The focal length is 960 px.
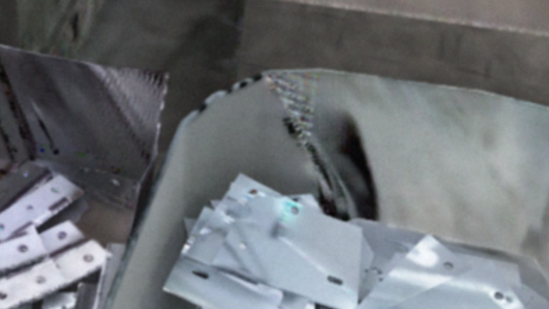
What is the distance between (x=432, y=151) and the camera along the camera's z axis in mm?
490

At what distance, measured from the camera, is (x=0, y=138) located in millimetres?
525

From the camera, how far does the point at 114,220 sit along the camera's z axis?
1.691 feet

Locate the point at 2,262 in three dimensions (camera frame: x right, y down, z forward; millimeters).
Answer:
(-131, 52, 464)

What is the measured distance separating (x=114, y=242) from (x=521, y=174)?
0.21 meters

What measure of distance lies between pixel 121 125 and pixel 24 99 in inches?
2.06

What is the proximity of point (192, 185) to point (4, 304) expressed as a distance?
0.10 metres

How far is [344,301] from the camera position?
426mm

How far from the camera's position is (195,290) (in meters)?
0.41

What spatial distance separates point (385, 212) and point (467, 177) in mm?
48

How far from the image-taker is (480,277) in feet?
1.44

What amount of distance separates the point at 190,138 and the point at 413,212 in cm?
14.0

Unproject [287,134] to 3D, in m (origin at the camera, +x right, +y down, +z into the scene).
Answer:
(0.007, -0.010, 0.488)

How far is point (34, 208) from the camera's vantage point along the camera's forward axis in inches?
19.56

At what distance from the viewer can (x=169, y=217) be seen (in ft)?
1.42

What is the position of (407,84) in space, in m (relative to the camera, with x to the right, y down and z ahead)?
(0.065, -0.034, 0.470)

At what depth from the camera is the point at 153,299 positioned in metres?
0.43
